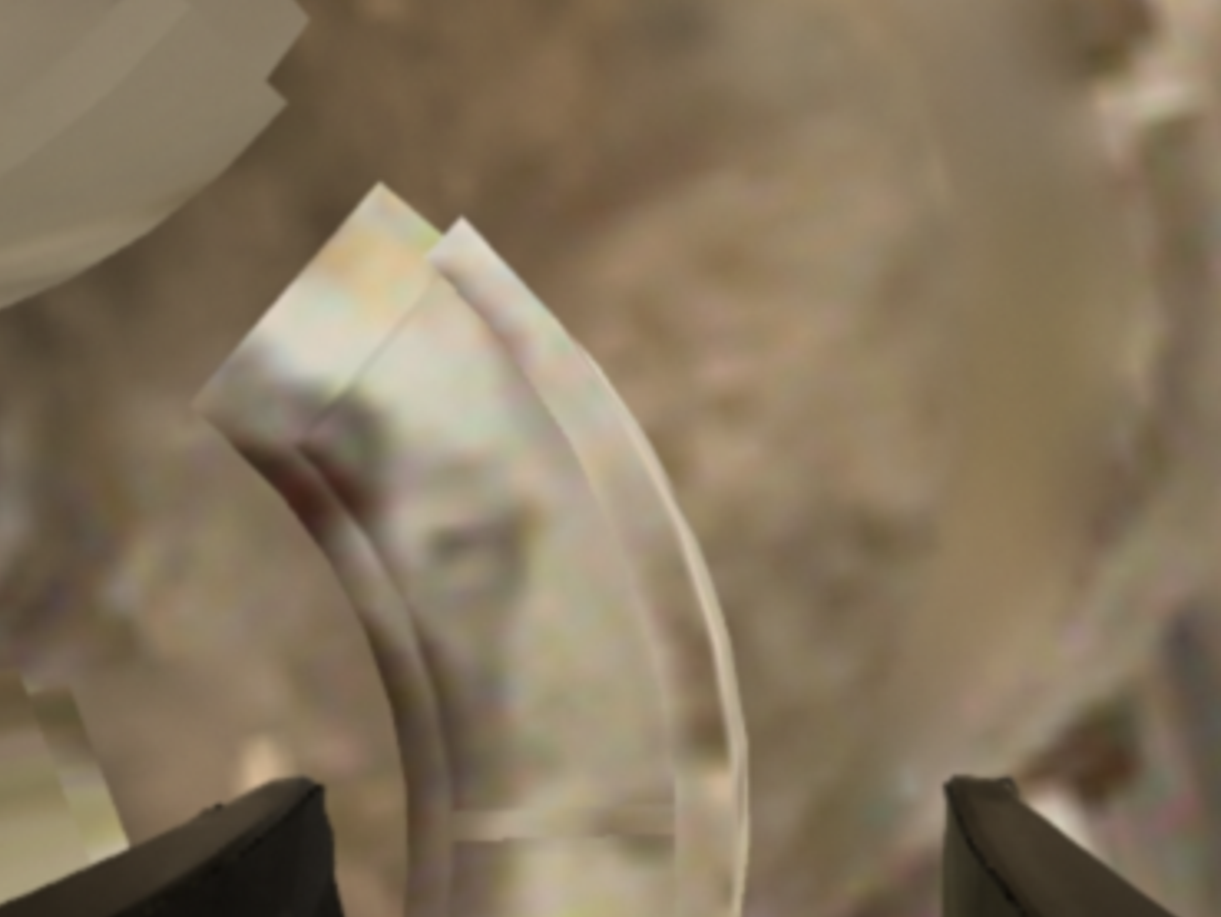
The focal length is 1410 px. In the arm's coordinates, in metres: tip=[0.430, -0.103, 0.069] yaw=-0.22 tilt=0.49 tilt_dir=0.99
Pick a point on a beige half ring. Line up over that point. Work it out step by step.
Beige half ring: pixel (382, 375)
Spot straight below the gripper: (624, 816)
Offset right in the image: about -0.019 m
Offset up in the image: about 0.036 m
Image right, in the arm's axes = (cos(yaw), sin(yaw)) = (cos(-0.22), sin(-0.22)) = (0.976, -0.218)
Image up, in the arm's axes = (-sin(yaw), cos(yaw)) = (0.218, 0.976)
Move = offset right * image right + offset up * image up = -0.019 * (0.976, -0.218) + 0.036 * (0.218, 0.976) = (-0.011, 0.039) m
New position = tip + move = (0.430, -0.103) + (-0.011, 0.039) = (0.419, -0.064) m
Length of the move = sqrt((-0.011)^2 + 0.039^2) = 0.041 m
Lined up before the move (within 0.02 m)? 0.041 >= 0.02, so no
